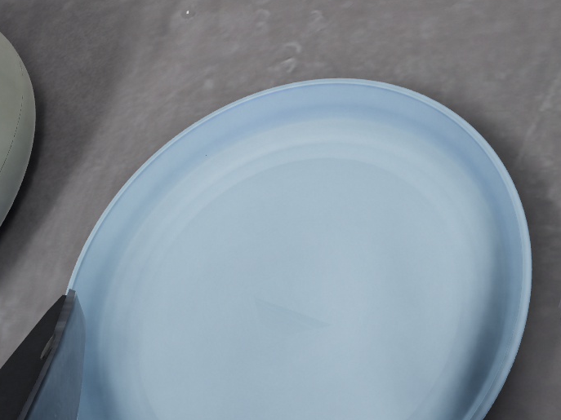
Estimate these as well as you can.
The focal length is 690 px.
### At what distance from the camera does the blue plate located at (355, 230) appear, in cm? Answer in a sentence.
The blue plate located at (355, 230) appears at a camera distance of 29.0cm.

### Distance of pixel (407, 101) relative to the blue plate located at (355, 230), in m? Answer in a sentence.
The actual distance between the blue plate located at (355, 230) and pixel (407, 101) is close to 0.057m.

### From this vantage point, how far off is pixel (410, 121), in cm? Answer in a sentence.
Measured from the camera, pixel (410, 121) is 29.3cm away.

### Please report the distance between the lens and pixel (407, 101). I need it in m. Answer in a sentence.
From the lens, pixel (407, 101) is about 0.289m away.

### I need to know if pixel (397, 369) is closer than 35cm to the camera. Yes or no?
Yes

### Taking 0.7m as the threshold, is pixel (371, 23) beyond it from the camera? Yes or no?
No

